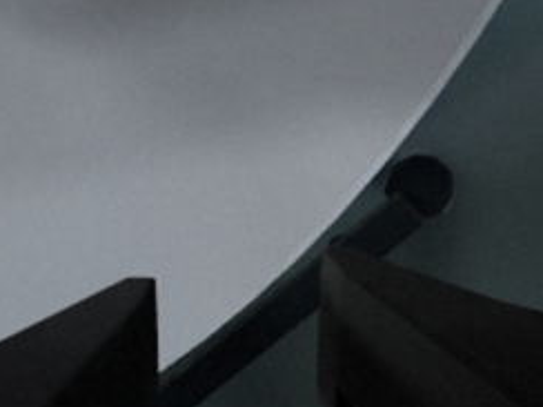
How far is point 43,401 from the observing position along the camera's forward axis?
5.0 centimetres

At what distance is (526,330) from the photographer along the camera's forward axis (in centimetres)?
5.4

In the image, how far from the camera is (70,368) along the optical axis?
0.188 ft

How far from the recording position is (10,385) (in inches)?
2.08

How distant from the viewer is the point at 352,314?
0.247 feet

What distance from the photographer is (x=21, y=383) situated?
0.053m
